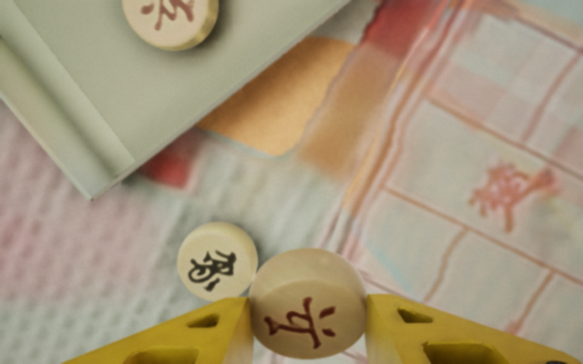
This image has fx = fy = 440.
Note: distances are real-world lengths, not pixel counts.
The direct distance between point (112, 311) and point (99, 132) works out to 69 millimetres.
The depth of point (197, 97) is 137 millimetres.
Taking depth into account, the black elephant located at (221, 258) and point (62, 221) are 63 millimetres apart.
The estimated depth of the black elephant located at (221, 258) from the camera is 143 millimetres.
